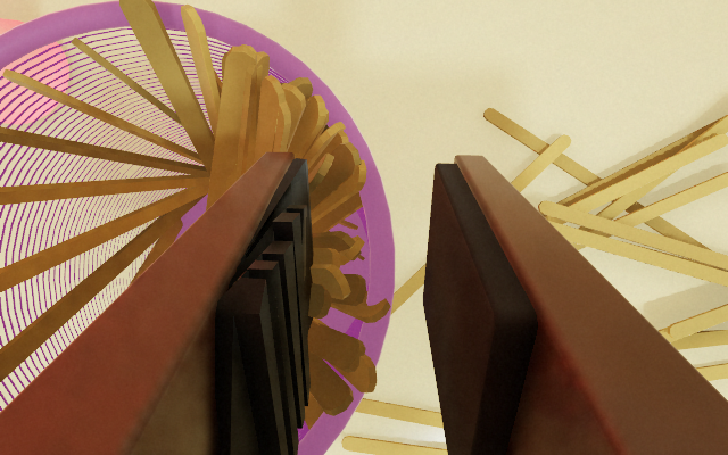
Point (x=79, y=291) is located 74 millimetres from the end effector's fingertips.
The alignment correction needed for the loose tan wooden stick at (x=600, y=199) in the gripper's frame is 83 millimetres right and 29 millimetres down.
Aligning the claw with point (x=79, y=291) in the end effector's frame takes 67 millimetres left and 25 millimetres down.
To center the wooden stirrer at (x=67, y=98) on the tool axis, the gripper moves 57 millimetres left and 17 millimetres up.
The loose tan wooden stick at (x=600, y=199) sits 121 millimetres from the gripper's fingertips.
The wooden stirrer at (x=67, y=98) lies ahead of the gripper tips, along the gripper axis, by 21 millimetres.
